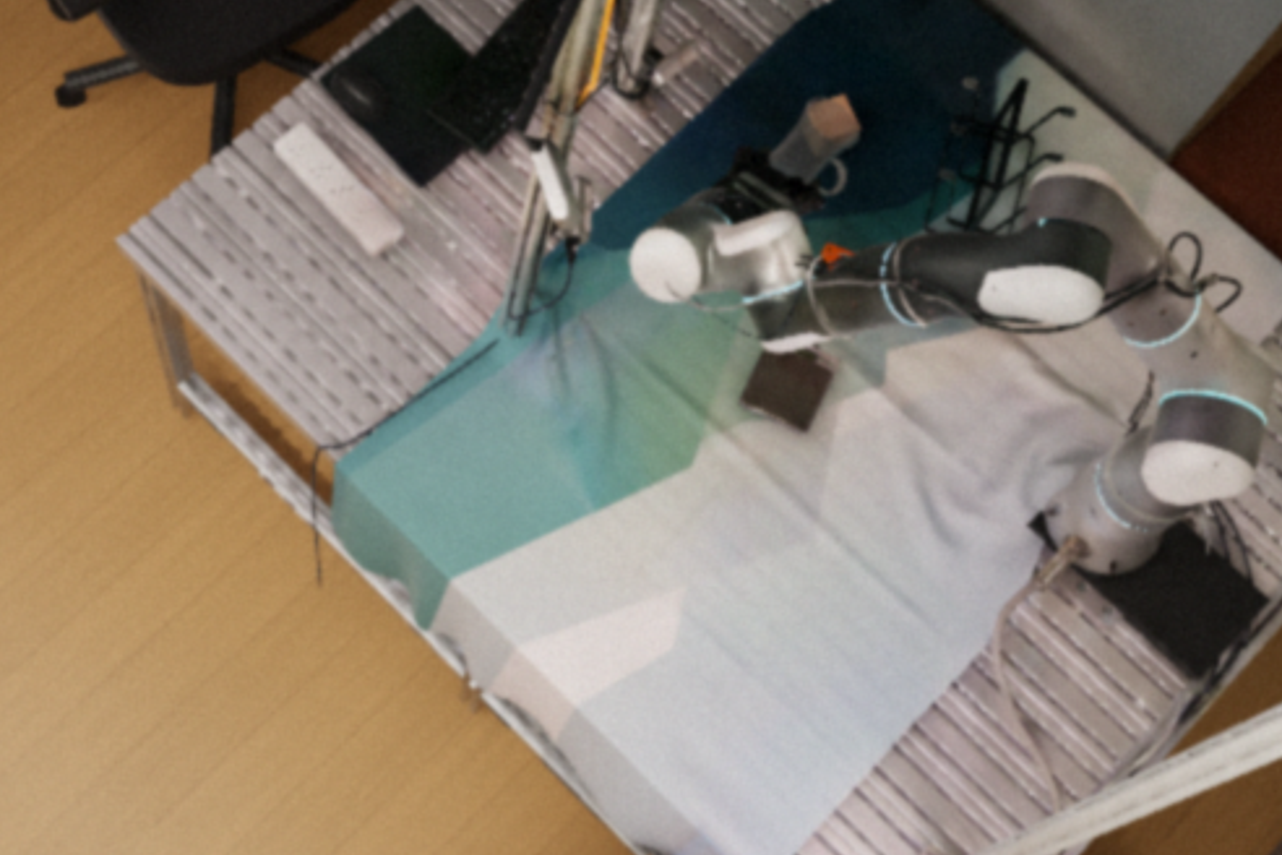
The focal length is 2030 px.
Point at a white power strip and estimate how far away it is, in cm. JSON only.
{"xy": [319, 170], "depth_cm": 293.2}
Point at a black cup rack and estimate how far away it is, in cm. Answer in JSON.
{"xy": [975, 222], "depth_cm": 289.2}
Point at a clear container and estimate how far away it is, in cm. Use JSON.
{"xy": [811, 139], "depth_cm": 281.4}
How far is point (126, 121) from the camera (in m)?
3.808
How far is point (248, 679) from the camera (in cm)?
345.7
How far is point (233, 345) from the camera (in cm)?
286.6
